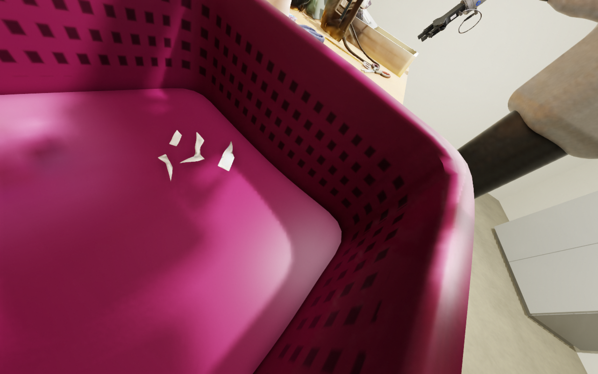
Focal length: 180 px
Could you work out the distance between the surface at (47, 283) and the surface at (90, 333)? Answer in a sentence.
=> It's about 3.0cm.
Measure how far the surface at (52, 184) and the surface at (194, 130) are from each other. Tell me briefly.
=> Around 8.9cm, point to point.
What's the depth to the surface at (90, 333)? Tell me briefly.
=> Estimated at 7.6cm.
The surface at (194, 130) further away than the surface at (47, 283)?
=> yep
